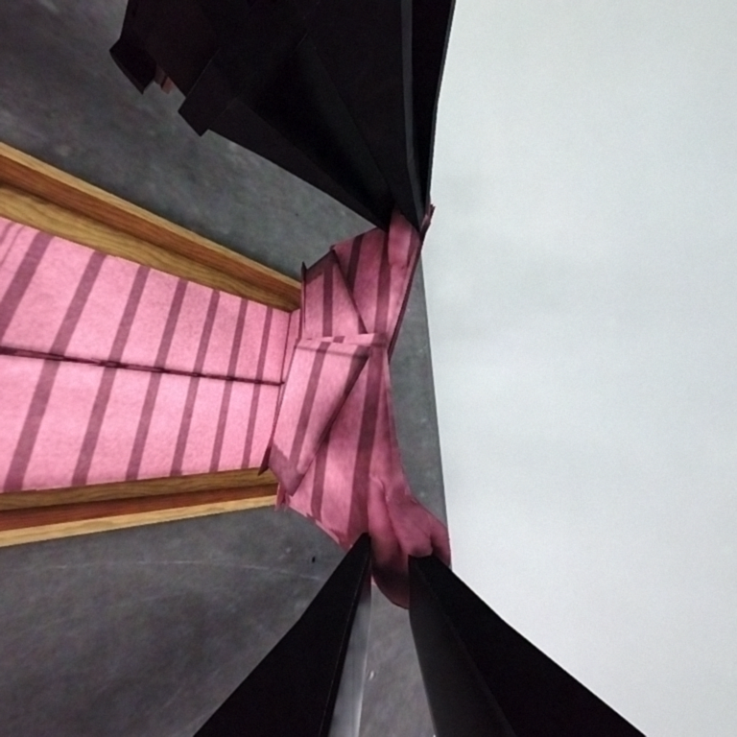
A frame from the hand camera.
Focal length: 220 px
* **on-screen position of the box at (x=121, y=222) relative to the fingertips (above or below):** above
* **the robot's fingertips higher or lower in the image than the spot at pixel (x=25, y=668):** higher
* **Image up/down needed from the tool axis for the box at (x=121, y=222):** up
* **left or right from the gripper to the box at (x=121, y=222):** left
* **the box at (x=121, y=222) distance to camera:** 0.18 metres
